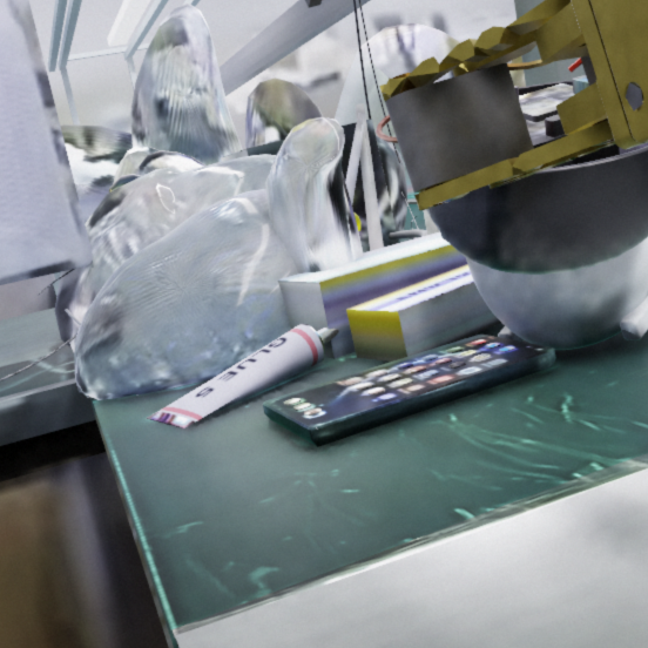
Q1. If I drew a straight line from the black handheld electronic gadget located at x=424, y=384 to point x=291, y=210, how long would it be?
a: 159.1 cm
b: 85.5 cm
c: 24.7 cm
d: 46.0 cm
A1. c: 24.7 cm

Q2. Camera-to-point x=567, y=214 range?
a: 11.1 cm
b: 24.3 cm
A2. b: 24.3 cm

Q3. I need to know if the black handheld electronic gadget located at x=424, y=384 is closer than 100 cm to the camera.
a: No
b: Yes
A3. b: Yes

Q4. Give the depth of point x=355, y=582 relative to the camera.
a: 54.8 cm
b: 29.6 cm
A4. b: 29.6 cm

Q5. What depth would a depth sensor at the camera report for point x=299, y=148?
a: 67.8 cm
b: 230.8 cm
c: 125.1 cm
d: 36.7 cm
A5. a: 67.8 cm

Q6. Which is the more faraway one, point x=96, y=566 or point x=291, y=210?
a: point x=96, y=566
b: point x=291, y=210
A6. a: point x=96, y=566

